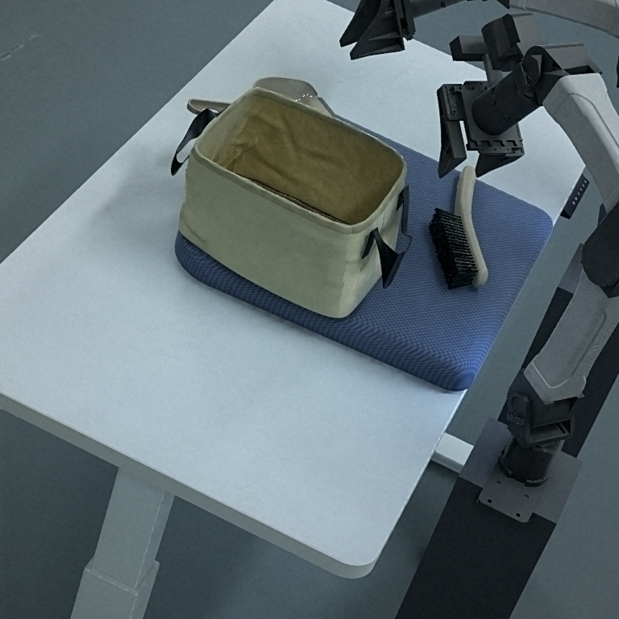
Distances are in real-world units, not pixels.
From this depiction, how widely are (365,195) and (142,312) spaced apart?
0.372m

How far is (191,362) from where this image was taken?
2.248m

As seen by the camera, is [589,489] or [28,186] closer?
[589,489]

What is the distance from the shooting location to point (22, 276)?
229.0 centimetres

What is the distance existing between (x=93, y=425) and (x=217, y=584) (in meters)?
0.904

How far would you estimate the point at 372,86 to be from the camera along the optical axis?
289.2 centimetres

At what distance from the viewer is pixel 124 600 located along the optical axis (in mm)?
2318

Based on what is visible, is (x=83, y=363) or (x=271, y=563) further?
(x=271, y=563)

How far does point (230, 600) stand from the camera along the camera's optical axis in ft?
9.625

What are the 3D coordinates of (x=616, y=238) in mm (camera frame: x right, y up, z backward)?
(358, 82, -2072)

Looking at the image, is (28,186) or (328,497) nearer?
(328,497)

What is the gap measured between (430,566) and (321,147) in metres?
0.590

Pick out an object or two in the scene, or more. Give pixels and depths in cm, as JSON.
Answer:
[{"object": "beige fabric basket", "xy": [252, 206], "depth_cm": 226.4}, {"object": "beige brush", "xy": [454, 250], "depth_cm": 244.6}]

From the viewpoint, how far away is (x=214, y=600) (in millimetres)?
2925

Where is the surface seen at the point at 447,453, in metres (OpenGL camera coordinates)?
(0.257, -0.268, -3.311)

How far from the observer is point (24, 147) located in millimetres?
3754

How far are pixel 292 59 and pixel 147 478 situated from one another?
1011 mm

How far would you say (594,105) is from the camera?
6.975 feet
